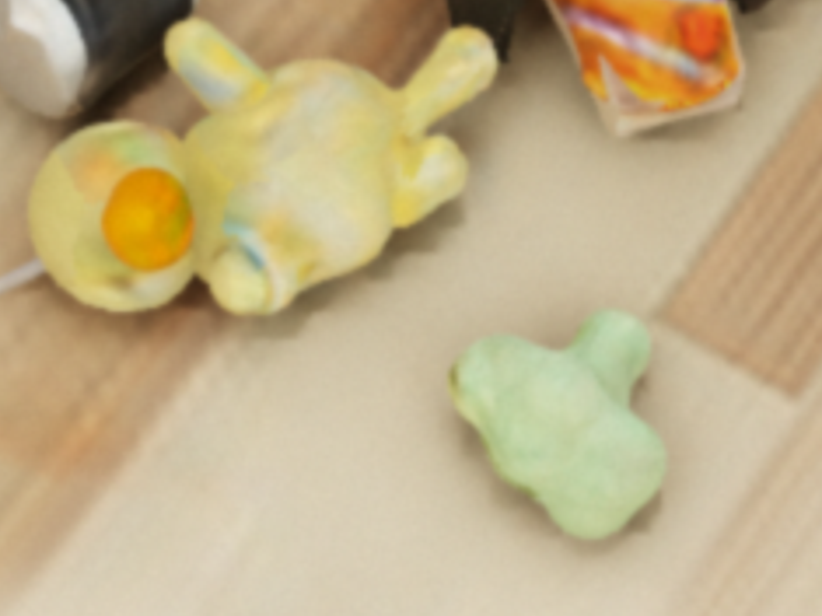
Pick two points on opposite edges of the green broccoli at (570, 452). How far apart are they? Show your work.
Actual size ~ 3.4 cm
Opposite edges: (545, 347), (591, 538)
Size in the image = sqrt((591 - 545)**2 + (538 - 347)**2) = 196 px
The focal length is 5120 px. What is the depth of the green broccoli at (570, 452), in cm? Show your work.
Distance = focal length * actual size / size in the image = 5120 * 3.4 / 196 = 88.8 cm
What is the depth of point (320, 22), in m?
0.917
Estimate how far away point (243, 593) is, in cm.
86.4
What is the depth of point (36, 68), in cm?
88.4
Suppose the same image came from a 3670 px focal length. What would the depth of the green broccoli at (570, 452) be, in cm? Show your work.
Distance = focal length * actual size / size in the image = 3670 * 3.4 / 196 = 63.7 cm
